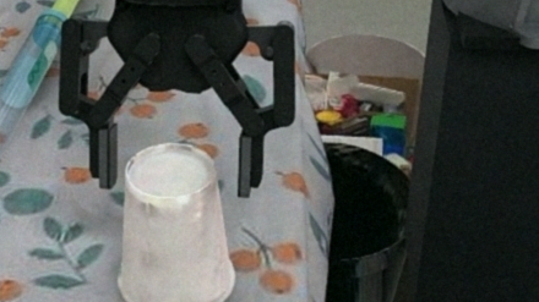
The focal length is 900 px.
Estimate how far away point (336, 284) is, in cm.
120.1
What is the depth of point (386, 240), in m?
1.374
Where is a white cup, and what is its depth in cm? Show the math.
Pixel: (186, 250)
Opposite edges: (124, 231), (225, 231)
Span in pixels = 225 − 124 = 101 px
Actual span ≈ 6.2 cm
Distance = focal length × actual span ÷ span in pixels = 900 × 6.2 ÷ 101 = 55.2 cm
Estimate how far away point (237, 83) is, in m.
0.525
